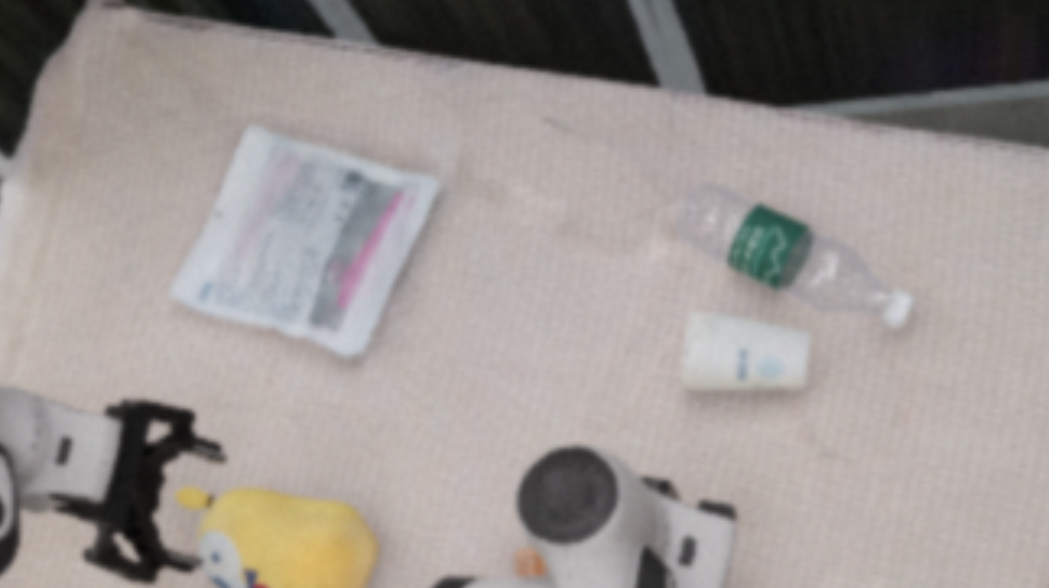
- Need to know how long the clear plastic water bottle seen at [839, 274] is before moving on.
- close to 0.20 meters
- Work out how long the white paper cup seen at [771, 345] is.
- close to 0.09 meters
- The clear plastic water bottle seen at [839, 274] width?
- The clear plastic water bottle seen at [839, 274]: about 0.06 meters.
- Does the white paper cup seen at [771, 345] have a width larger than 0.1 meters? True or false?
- False.
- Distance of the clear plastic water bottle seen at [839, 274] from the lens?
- It's 1.50 meters away.
